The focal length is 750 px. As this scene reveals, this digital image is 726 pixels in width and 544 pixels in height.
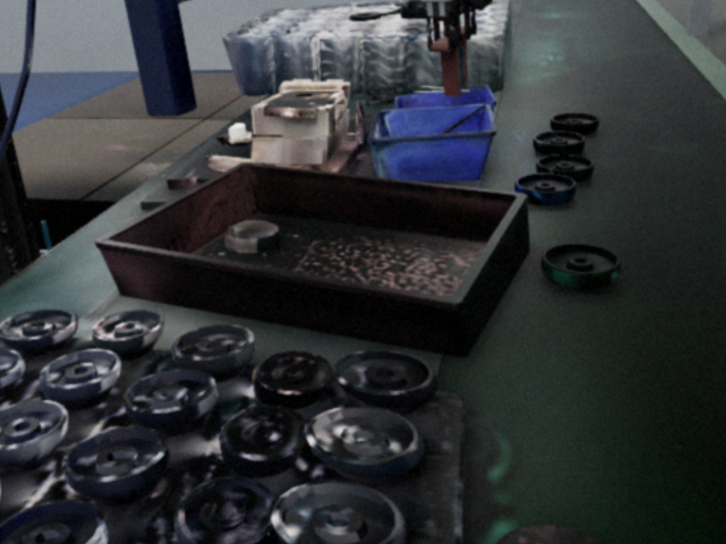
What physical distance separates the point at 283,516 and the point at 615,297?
0.366m

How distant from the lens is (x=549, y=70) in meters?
1.463

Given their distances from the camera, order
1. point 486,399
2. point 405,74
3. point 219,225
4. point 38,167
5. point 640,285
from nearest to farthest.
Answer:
point 486,399, point 640,285, point 219,225, point 405,74, point 38,167

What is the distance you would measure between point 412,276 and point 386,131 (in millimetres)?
384

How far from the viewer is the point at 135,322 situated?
561mm

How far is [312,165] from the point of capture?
2.977 ft

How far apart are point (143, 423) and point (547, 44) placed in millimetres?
1517

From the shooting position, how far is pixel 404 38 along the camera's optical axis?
1315 mm

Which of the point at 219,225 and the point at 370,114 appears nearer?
the point at 219,225

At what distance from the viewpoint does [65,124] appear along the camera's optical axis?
99.53 inches

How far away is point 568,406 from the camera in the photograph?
1.627ft

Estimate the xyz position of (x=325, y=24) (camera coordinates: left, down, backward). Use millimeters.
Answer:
(73, -476, -1443)

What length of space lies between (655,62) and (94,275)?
1197 mm

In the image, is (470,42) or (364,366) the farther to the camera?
(470,42)

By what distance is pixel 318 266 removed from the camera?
68.5cm

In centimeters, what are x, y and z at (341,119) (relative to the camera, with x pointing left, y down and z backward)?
(2.7, -18.6, -91.7)

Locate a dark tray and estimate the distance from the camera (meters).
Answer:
(423, 213), 0.740 meters

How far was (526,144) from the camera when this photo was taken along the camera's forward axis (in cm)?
102.9
